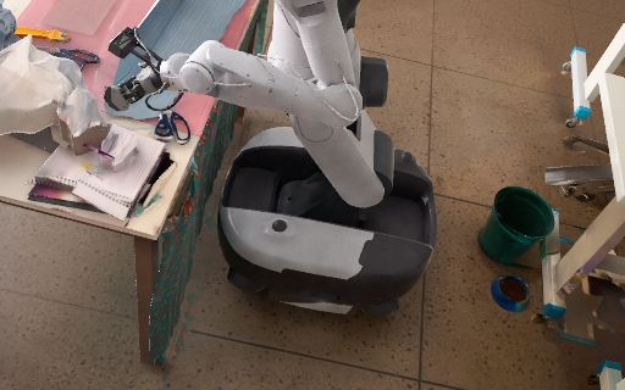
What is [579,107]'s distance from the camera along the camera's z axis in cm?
306.9

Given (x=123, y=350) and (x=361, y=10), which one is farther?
(x=361, y=10)

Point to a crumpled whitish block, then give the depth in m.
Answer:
(120, 145), 1.529 m

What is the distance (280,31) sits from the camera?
1.65m

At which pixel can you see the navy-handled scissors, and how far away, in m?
(170, 124), 1.659 m

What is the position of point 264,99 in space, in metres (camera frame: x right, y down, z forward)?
(-0.102, -0.203, 1.388)

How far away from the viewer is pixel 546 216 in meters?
2.54

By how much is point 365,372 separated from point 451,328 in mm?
379

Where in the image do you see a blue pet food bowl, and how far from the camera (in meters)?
[516, 301], 2.431 meters

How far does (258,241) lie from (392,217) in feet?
1.77

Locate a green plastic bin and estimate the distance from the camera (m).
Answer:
[514, 219], 2.662 m

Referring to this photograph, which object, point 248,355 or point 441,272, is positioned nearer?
point 248,355

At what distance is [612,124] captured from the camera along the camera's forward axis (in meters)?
1.99

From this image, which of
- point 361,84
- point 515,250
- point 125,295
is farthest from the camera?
point 515,250

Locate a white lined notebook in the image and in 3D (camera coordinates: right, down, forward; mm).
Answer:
(76,188), at (-522, -15, 1452)

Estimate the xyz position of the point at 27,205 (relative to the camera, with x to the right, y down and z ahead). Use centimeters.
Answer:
(-63.8, 2.3, 146.9)

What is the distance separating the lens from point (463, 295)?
96.75 inches

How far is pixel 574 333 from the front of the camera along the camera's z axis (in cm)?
244.3

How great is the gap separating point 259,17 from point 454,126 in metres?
1.11

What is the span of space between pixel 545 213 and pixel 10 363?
1.95 metres

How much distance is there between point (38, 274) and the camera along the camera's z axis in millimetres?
2189

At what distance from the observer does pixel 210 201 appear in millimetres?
2512
